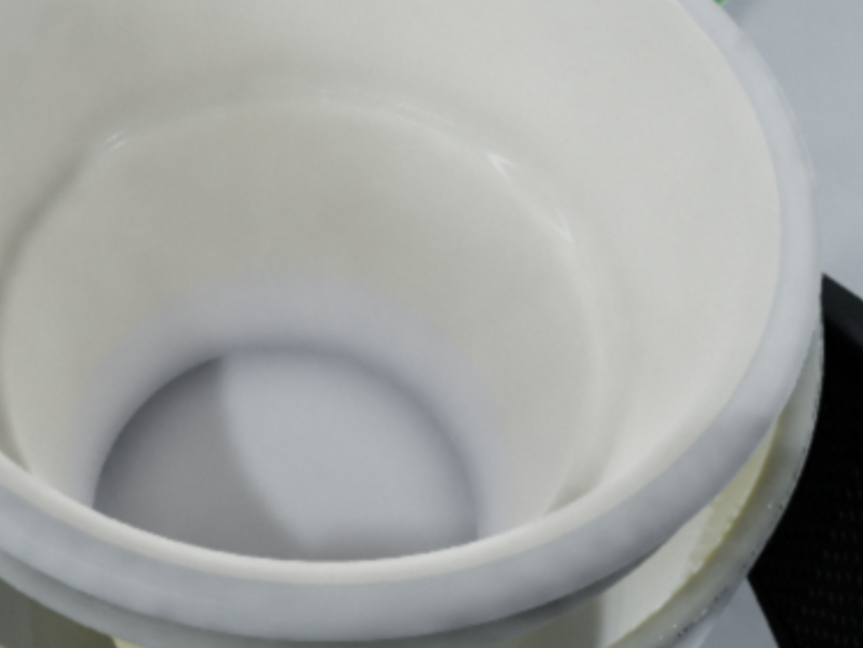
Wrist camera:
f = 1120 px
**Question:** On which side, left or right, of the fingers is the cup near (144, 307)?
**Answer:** Left.

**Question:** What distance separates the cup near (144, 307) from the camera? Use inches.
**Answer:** 5.4 inches.

